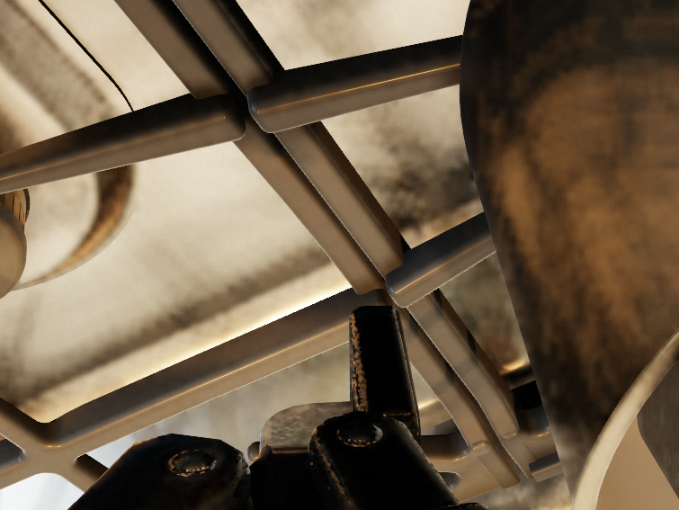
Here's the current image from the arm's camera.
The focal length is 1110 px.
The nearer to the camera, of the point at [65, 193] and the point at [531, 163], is the point at [531, 163].
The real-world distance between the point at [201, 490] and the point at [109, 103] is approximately 219 millimetres.
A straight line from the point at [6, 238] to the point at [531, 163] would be 172 millimetres long.
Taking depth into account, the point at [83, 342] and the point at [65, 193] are 89 millimetres apart.
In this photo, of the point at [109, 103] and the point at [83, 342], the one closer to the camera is the point at [109, 103].
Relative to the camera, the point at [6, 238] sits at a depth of 296 millimetres.
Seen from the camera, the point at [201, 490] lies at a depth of 112 millimetres.
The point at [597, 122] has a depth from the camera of 154 millimetres.
